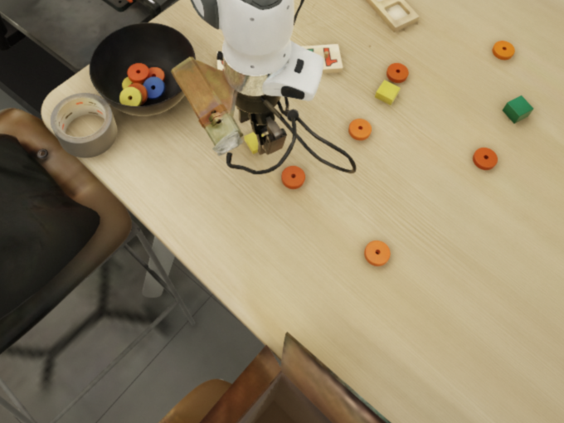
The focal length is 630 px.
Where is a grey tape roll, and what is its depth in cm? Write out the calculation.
Position in the image: (83, 148)
Edge pixels: (69, 95), (99, 154)
Apparent size = √((99 - 69)² + (154 - 95)²) = 66 px
True size ≈ 10.6 cm
Depth = focal length · true size / apparent size = 630 · 10.6 / 66 = 101.2 cm
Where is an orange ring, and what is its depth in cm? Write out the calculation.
Position in the image: (483, 156)
Edge pixels: (472, 158), (497, 158)
Apparent size = 497 - 472 = 25 px
True size ≈ 3.9 cm
Depth = focal length · true size / apparent size = 630 · 3.9 / 25 = 98.3 cm
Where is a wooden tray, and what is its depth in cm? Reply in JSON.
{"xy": [403, 13], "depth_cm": 115.0}
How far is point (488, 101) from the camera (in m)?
1.06
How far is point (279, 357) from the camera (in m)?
0.84
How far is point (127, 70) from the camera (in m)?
1.08
